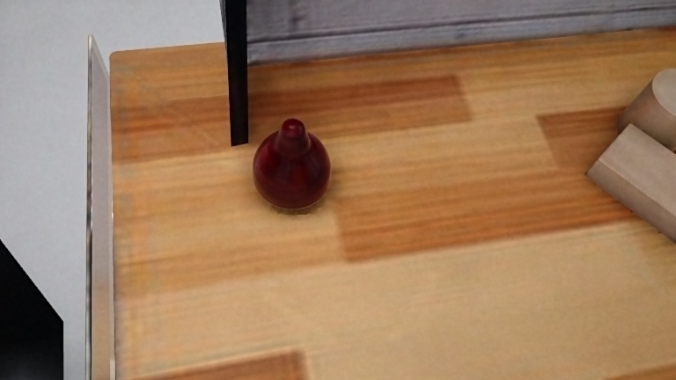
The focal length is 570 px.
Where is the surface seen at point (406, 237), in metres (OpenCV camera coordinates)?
(0.028, 0.019, 0.228)

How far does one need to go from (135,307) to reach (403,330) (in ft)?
0.323

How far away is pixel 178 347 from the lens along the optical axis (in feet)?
0.654

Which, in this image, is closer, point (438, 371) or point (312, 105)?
point (438, 371)

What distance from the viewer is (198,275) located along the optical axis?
213mm

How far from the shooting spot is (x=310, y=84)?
0.861ft

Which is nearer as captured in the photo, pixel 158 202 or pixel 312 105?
pixel 158 202

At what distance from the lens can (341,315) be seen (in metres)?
0.210

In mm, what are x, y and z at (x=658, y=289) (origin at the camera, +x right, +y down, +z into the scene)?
(128, 40, 226)

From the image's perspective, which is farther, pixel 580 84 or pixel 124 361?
pixel 580 84

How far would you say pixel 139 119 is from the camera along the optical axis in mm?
245

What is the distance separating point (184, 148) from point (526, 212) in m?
0.147

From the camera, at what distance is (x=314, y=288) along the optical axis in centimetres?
21.4

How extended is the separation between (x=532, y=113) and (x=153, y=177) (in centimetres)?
17.2

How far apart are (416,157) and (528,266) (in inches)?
2.56

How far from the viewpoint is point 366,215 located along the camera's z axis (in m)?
0.232

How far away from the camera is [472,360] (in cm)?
20.6
